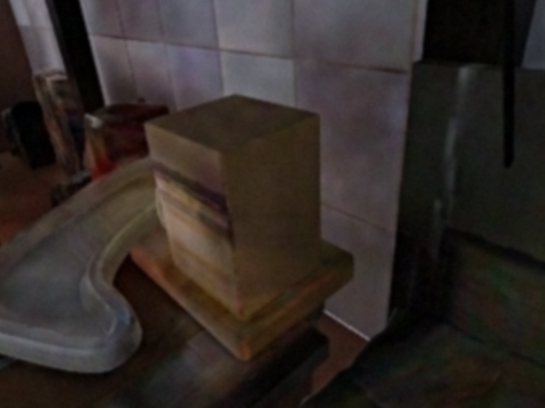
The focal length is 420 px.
Would you mind estimating how wide the small carton at pixel (235, 167) is (cm)? Just the number.
=> 17.7
